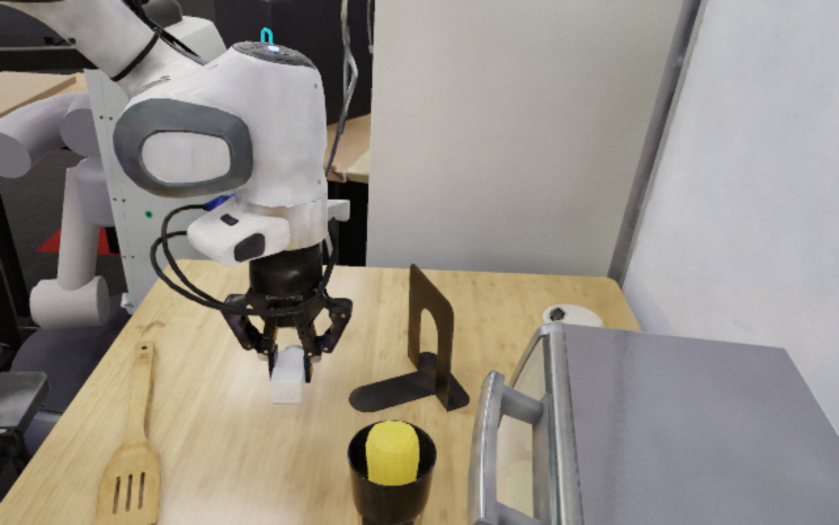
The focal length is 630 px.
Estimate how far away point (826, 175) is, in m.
0.624
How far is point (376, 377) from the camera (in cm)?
83.0
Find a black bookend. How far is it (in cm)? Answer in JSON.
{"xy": [383, 398], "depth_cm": 79.3}
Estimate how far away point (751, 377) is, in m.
0.473
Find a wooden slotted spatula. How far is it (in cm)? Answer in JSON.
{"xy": [129, 460], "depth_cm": 67.9}
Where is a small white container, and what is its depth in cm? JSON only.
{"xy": [290, 361], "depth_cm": 70.4}
